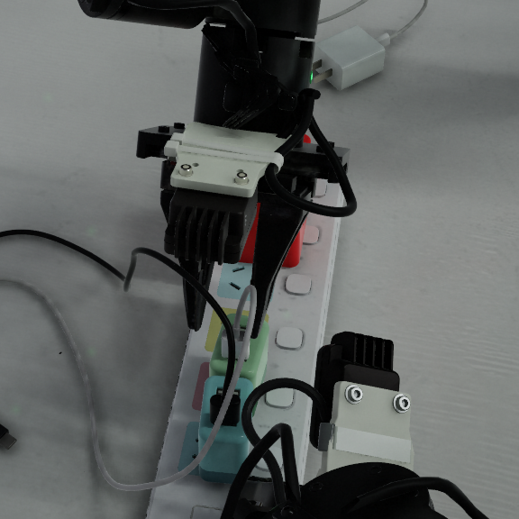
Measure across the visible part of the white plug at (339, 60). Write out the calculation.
Real size ≈ 5.0 cm
Opposite edges: (317, 71), (379, 43)
Size in pixels = sqrt((379 - 317)^2 + (71 - 43)^2) = 68 px
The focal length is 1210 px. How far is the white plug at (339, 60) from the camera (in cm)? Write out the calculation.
Depth = focal length * real size / size in pixels = 1210 * 5.0 / 68 = 89.0 cm
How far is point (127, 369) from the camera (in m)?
0.738
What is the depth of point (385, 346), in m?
0.562
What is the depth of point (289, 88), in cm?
59.1
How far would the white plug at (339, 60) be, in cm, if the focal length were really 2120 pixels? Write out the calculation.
Depth = focal length * real size / size in pixels = 2120 * 5.0 / 68 = 155.9 cm
